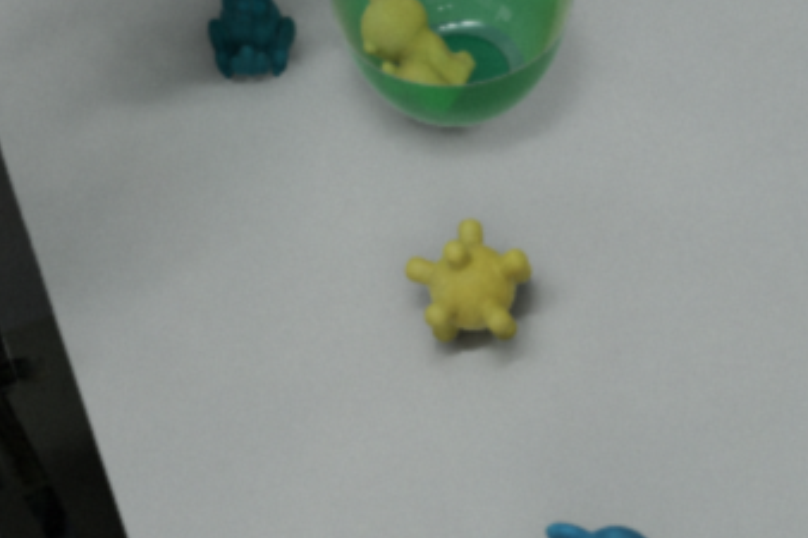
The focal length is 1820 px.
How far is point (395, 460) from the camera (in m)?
1.03
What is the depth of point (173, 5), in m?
1.25
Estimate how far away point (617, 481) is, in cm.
101.1
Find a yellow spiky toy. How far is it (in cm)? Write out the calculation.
Location: (484, 297)
Opposite edges: (427, 322), (523, 252)
Span in the image = sqrt((523 - 427)**2 + (322 - 252)**2) = 119 px
True span ~ 6.7 cm
Distance = focal length * true span / span in the image = 1820 * 6.7 / 119 = 102.5 cm
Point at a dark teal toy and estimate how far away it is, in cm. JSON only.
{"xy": [252, 15], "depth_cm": 117.9}
